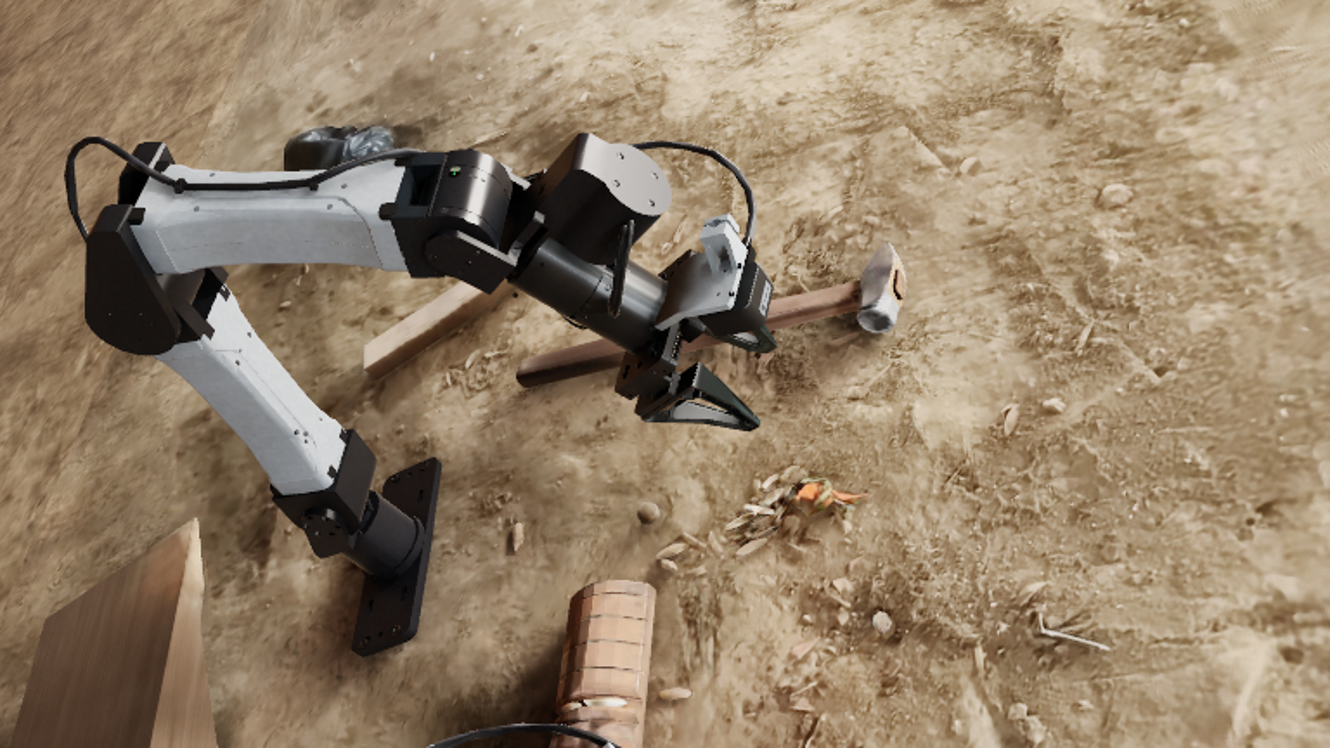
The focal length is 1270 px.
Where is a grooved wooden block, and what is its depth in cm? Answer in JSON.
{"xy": [620, 658], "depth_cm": 93.2}
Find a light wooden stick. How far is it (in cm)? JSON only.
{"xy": [390, 345], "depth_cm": 138.4}
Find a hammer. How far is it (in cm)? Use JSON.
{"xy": [884, 279], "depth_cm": 100.7}
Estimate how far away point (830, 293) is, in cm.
104.2
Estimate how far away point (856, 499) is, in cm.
92.2
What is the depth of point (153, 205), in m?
0.837
